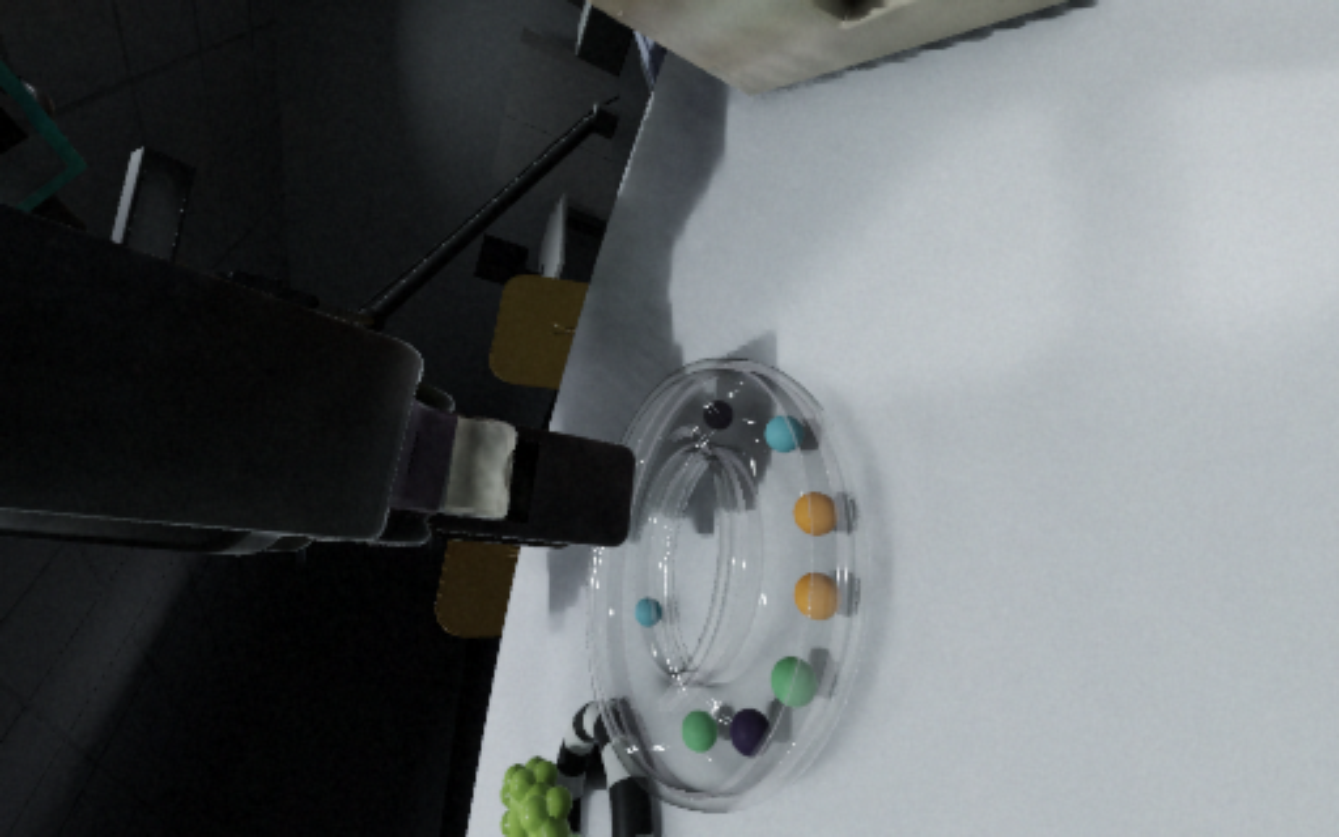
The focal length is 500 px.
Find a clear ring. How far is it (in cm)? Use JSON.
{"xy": [812, 626], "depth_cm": 6.5}
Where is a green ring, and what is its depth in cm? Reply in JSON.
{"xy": [550, 804], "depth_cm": 11.7}
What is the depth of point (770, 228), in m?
0.128
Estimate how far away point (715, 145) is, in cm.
17.4
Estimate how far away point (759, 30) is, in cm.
10.8
